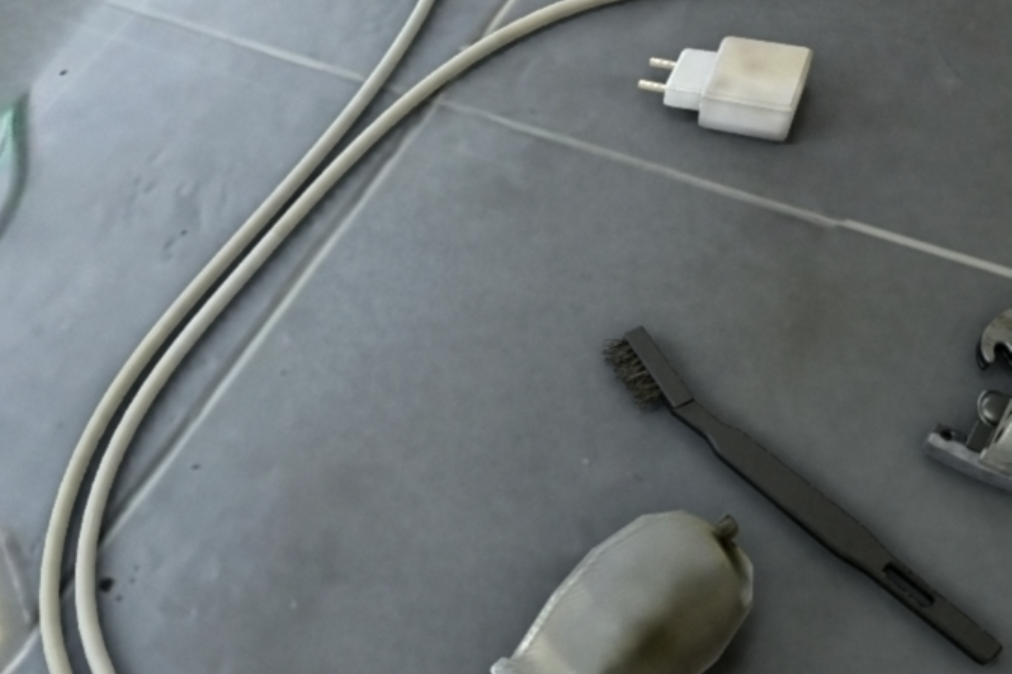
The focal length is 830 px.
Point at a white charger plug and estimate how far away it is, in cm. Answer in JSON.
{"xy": [738, 80], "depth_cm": 41.8}
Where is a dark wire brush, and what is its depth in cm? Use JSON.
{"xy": [827, 525], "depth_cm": 33.3}
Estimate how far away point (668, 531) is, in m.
0.306
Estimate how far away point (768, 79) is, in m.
0.415
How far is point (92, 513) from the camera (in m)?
0.400
